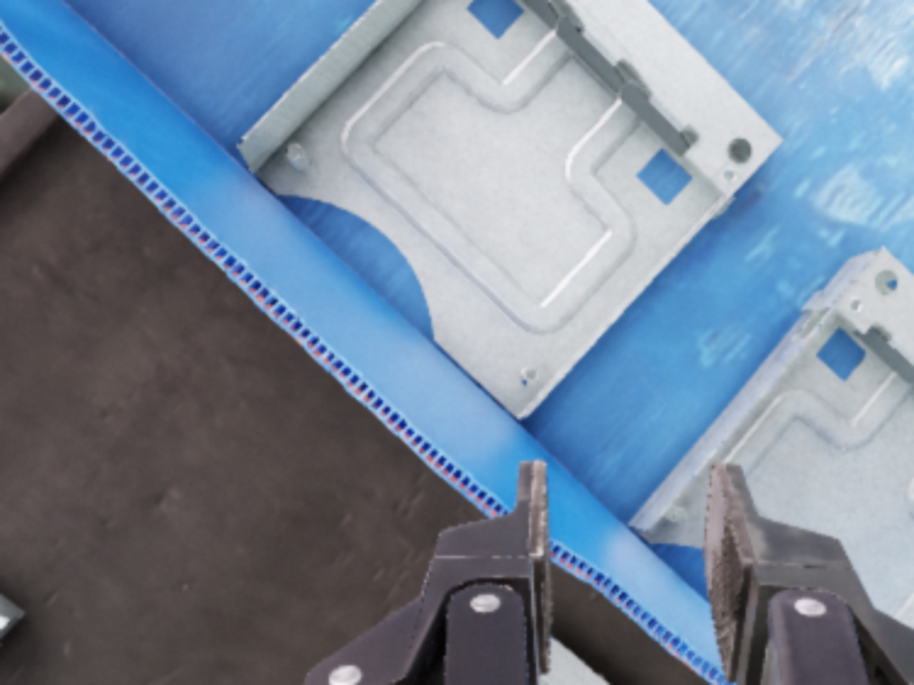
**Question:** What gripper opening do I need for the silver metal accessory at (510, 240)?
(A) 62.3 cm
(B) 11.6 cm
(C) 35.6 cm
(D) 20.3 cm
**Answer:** (B)

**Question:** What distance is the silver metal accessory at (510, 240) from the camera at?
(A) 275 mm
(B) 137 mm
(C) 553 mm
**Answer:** (A)

